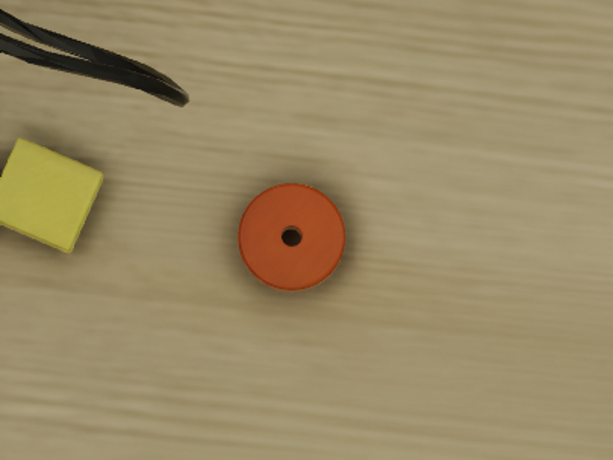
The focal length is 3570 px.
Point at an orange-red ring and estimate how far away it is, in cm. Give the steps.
Location: (298, 261)
Edge pixels: (291, 183), (291, 292)
Apparent size = 292 - 183 = 109 px
Physical size ≈ 3.7 cm
Depth = focal length × physical size / apparent size = 3570 × 3.7 / 109 = 121.2 cm
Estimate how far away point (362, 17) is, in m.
1.24
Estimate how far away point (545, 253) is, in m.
1.24
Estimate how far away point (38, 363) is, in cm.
122.2
